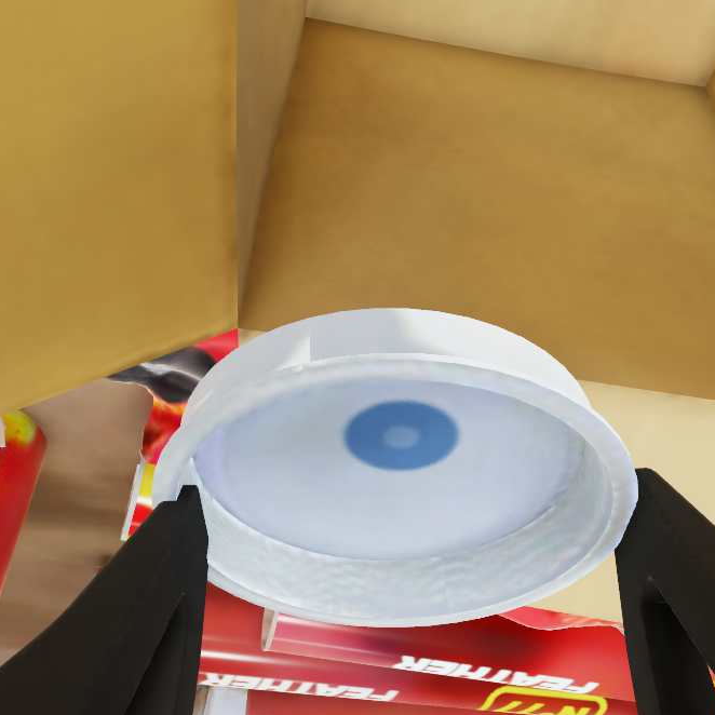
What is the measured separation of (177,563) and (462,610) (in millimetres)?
52

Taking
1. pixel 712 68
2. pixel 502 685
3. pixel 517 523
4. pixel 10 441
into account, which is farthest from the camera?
pixel 502 685

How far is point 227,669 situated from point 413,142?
371 mm

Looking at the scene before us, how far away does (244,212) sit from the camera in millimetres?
173

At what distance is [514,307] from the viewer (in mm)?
202

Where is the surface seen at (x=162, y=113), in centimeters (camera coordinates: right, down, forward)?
(-2.9, -3.6, 13.4)

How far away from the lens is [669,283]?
0.700 feet

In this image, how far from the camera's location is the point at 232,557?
0.132 meters

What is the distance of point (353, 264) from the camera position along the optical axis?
7.98 inches

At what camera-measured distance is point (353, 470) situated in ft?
0.417

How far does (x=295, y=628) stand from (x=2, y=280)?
36.6 centimetres

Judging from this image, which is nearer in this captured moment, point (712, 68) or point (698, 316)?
point (698, 316)

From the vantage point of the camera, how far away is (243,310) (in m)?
0.186

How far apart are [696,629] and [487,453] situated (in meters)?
0.039

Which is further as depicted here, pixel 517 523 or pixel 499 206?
pixel 499 206

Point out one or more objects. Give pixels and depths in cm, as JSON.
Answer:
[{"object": "tube cap", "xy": [476, 510], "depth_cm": 13.5}]

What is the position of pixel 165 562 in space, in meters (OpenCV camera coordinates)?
(-0.023, 0.024, 0.102)

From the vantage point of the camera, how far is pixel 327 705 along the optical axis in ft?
1.940
